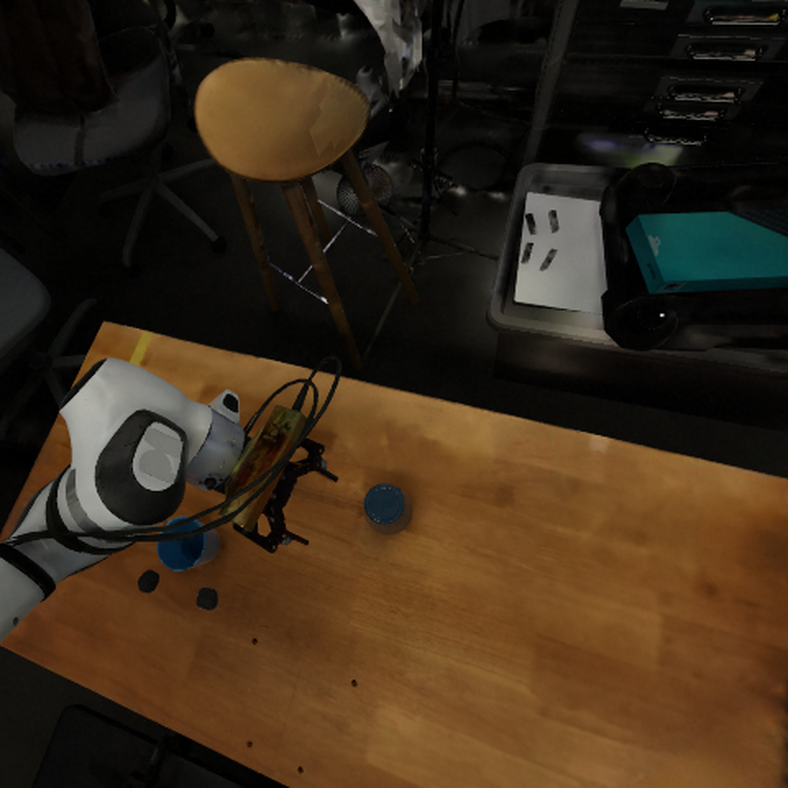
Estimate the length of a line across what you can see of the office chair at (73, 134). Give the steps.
Physical size: about 51.7 cm
Opposite edges: (18, 156), (168, 98)
Apparent size = sqrt((168 - 18)^2 + (156 - 98)^2) = 161 px
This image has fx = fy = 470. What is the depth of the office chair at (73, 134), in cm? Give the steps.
Depth = focal length * physical size / apparent size = 470 * 51.7 / 161 = 150.9 cm
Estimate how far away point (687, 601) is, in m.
0.637
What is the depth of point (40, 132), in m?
1.503
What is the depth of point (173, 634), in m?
0.746
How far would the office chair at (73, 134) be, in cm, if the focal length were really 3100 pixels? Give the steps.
Depth = focal length * physical size / apparent size = 3100 * 51.7 / 161 = 995.5 cm
